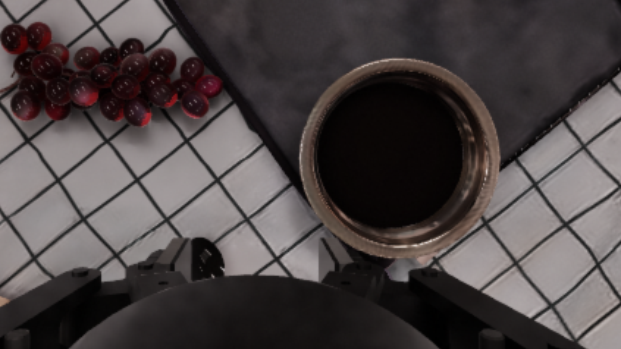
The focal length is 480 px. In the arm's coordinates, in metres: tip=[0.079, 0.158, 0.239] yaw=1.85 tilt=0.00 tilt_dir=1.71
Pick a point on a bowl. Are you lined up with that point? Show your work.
Bowl: at (401, 173)
Spot straight below the gripper: (254, 193)
Error right in the image ~ 0.105 m
Error up in the image ~ 0.018 m
Image right, in the arm's axes = (cos(yaw), sin(yaw)) = (cos(1.85), sin(1.85)) = (-0.276, 0.961)
Image up, in the arm's axes = (-sin(yaw), cos(yaw)) = (-0.961, -0.276)
Move = error right * image right + error up * image up = 0.105 * (-0.276, 0.961) + 0.018 * (-0.961, -0.276) = (-0.046, 0.096) m
New position = tip + move = (0.079, 0.158) + (-0.046, 0.096) = (0.033, 0.254) m
Distance to move = sqrt((-0.046)**2 + 0.096**2) = 0.106 m
Lined up (within 0.02 m)? 0.106 >= 0.02, so no
